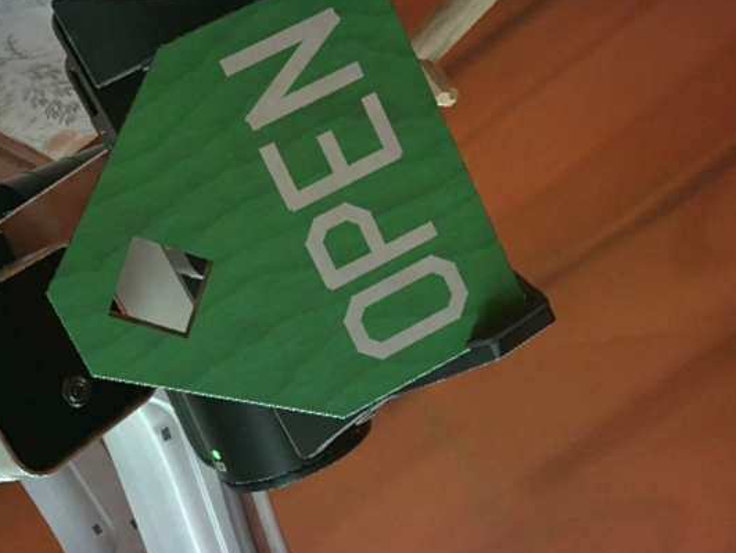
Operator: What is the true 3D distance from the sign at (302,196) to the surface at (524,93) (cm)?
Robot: 74.2
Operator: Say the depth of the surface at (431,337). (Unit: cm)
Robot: 18.5
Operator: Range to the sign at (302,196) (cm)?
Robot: 17.7
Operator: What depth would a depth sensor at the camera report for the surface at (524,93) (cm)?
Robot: 88.9
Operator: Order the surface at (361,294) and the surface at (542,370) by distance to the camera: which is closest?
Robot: surface at (361,294)
